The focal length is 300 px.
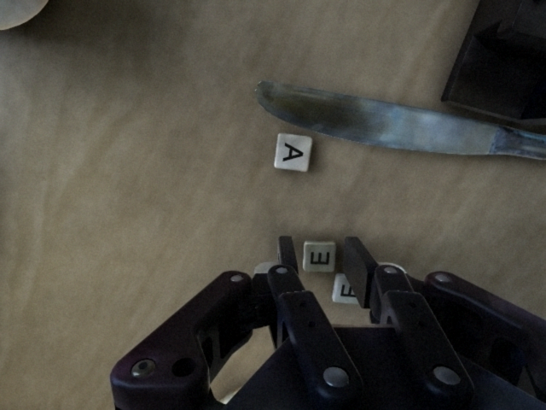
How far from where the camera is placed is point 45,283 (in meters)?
0.191

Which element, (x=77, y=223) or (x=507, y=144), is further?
(x=77, y=223)

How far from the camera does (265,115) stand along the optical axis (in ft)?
0.529

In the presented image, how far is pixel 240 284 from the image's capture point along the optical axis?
11.2 cm

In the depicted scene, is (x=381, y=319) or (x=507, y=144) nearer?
(x=381, y=319)

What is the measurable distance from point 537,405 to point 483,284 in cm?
14.1

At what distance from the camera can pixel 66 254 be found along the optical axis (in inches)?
7.29

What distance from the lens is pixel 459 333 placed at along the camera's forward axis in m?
0.119

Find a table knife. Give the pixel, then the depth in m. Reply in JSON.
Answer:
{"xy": [384, 127], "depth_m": 0.160}

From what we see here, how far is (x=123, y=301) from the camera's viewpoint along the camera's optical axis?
0.195 metres

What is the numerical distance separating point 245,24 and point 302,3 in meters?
0.029

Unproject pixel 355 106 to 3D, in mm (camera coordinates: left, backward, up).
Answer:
(-43, -157, 52)

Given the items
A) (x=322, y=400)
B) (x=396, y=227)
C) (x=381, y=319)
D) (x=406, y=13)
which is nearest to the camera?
(x=322, y=400)

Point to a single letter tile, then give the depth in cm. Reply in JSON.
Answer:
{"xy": [297, 146], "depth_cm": 16.1}

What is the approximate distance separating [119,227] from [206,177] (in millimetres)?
62

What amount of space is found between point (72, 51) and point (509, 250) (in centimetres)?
27.0

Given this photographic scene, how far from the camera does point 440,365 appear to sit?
7.2 cm

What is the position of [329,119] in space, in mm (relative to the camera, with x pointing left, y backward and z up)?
(-30, -159, 46)

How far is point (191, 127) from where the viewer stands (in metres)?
0.163
